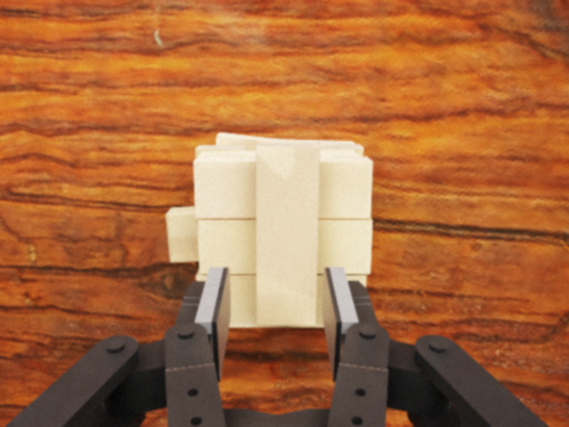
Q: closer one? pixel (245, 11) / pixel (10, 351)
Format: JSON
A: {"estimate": "pixel (245, 11)"}
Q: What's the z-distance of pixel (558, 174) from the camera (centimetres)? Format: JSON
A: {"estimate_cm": 33.1}
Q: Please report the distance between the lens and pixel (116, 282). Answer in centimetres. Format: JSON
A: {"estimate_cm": 34.7}
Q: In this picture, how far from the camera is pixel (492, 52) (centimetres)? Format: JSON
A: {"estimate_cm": 31.6}
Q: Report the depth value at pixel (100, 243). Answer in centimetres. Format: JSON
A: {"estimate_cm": 34.1}
